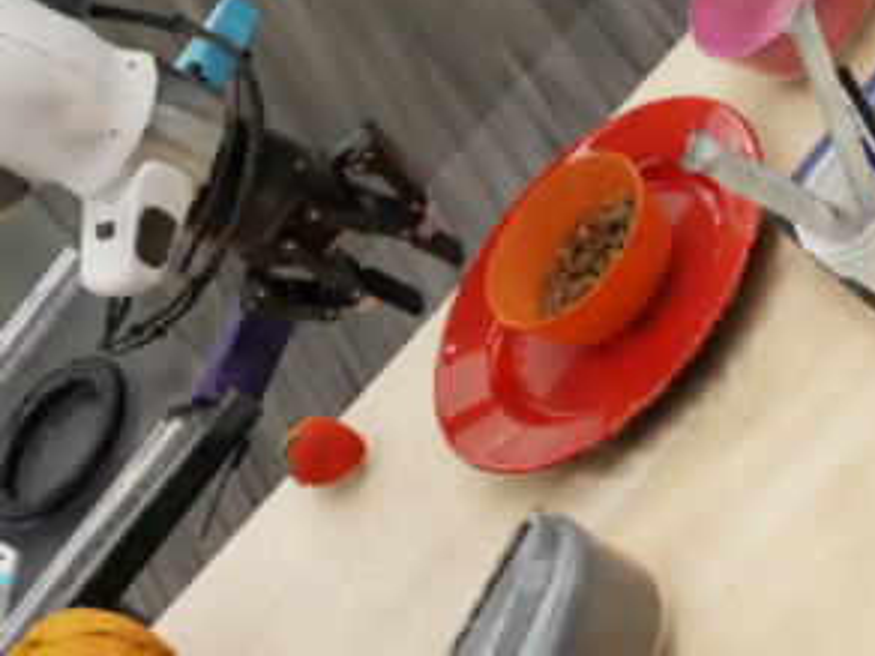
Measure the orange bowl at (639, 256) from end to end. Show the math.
Actual size ≈ 11.6 cm
Endpoints: (511, 326), (648, 188)
Apparent size = √((648 − 511)² + (326 − 188)²) = 194 px
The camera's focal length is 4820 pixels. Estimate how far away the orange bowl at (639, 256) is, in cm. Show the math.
Distance from the camera = focal length × actual size / apparent size = 4820 × 11.6 / 194 = 288.2 cm
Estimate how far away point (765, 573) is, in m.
2.58
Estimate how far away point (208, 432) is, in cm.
322.7
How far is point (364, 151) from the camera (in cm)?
271.8
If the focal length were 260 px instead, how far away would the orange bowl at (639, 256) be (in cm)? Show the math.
Distance from the camera = focal length × actual size / apparent size = 260 × 11.6 / 194 = 15.5 cm
